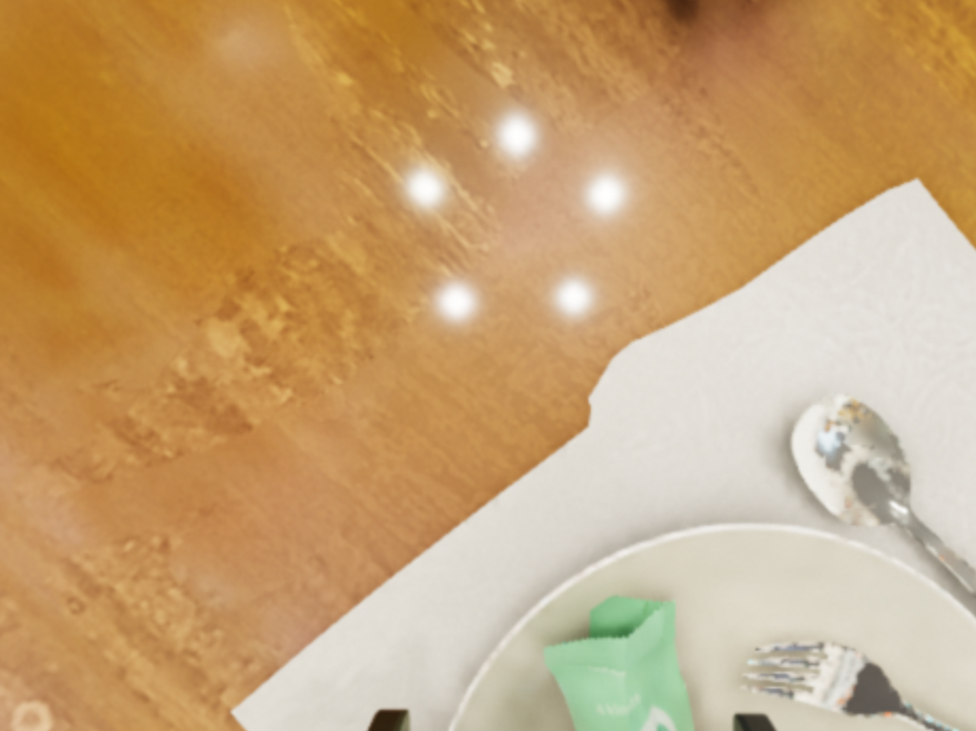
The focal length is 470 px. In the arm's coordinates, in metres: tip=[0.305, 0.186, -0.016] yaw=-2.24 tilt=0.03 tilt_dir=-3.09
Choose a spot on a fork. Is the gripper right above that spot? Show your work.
Fork: at (858, 698)
Going straight down, the gripper lands at: (562, 604)
Offset right in the image ≈ 0.113 m
Offset up in the image ≈ -0.045 m
Image right, in the arm's axes = (cos(yaw), sin(yaw)) = (cos(-2.24), sin(-2.24)) = (-0.620, -0.784)
Image up, in the arm's axes = (-sin(yaw), cos(yaw)) = (0.784, -0.620)
Move = offset right × image right + offset up × image up = 0.113 × (-0.620, -0.784) + (-0.045) × (0.784, -0.620) = (-0.105, -0.061) m
New position = tip + move = (0.305, 0.186) + (-0.105, -0.061) = (0.200, 0.125) m
Length of the move = √((-0.105)² + (-0.061)²) = 0.121 m
Lined up (within 0.02 m)? 0.121 ≥ 0.02, so no
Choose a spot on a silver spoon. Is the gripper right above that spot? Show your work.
Silver spoon: at (854, 479)
Going straight down, the gripper lands at: (562, 604)
Offset right in the image ≈ 0.119 m
Offset up in the image ≈ 0.034 m
Image right, in the arm's axes = (cos(yaw), sin(yaw)) = (cos(-2.24), sin(-2.24)) = (-0.620, -0.784)
Image up, in the arm's axes = (-sin(yaw), cos(yaw)) = (0.784, -0.620)
Move = offset right × image right + offset up × image up = 0.119 × (-0.620, -0.784) + 0.034 × (0.784, -0.620) = (-0.047, -0.114) m
New position = tip + move = (0.305, 0.186) + (-0.047, -0.114) = (0.258, 0.072) m
Length of the move = √((-0.047)² + (-0.114)²) = 0.123 m
Lined up (within 0.02 m)? 0.123 ≥ 0.02, so no
